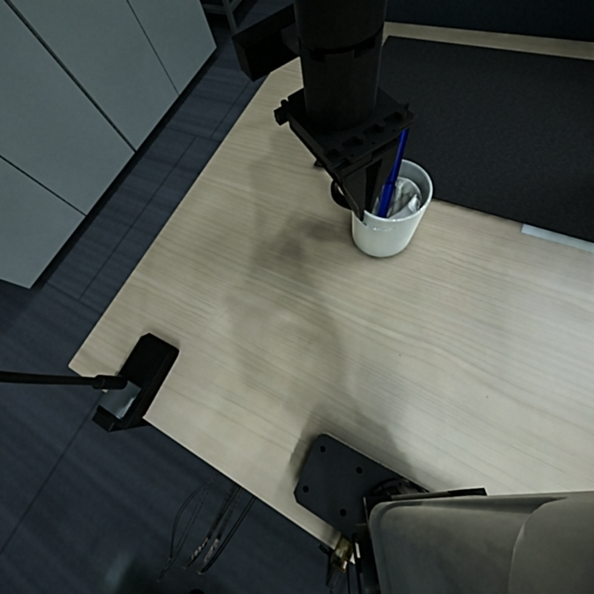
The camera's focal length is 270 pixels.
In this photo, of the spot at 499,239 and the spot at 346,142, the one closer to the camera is the spot at 346,142.
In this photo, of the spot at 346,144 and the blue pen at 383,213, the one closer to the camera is the spot at 346,144.
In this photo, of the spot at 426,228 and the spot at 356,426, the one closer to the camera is the spot at 356,426.
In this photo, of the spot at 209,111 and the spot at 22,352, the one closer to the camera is the spot at 22,352.
